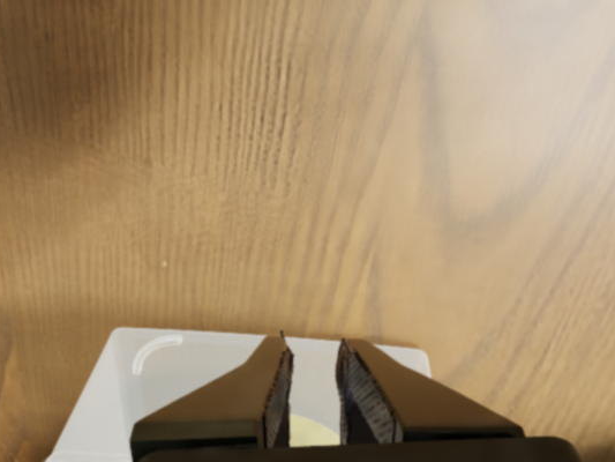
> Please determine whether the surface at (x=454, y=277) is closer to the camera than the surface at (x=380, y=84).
No.
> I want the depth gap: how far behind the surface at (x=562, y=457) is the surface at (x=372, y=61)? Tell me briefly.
Approximately 17.3 centimetres.
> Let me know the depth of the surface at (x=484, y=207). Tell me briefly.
The surface at (x=484, y=207) sits about 31.7 centimetres away.
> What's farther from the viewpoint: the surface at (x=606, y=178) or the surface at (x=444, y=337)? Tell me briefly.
I think the surface at (x=444, y=337).
